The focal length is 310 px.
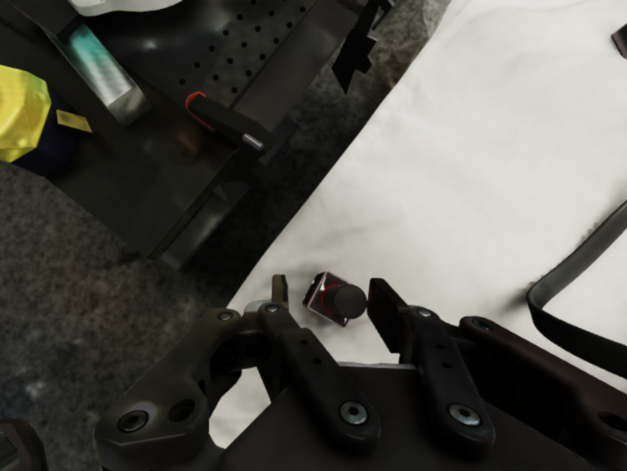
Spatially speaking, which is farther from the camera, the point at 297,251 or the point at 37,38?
the point at 37,38

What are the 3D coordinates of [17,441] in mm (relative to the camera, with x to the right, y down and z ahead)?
(-97, 67, 88)

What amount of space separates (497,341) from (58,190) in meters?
1.29

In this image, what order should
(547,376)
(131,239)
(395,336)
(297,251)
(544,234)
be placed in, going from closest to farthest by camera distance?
1. (547,376)
2. (395,336)
3. (297,251)
4. (544,234)
5. (131,239)

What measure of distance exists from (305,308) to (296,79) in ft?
0.85

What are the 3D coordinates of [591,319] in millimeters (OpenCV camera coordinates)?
(206, 63, 260)

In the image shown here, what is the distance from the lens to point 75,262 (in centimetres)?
92.5

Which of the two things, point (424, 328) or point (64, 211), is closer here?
point (424, 328)

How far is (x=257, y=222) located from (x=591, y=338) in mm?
933

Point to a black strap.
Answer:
(606, 349)

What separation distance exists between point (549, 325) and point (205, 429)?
0.21 m

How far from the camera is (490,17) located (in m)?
0.29

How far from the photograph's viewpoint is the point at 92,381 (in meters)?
0.87

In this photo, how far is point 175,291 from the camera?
0.96m

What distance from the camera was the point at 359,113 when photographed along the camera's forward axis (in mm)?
1169

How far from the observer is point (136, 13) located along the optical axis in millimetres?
328

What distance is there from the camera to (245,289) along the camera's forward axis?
22.0 centimetres

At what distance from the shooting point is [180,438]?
63 millimetres
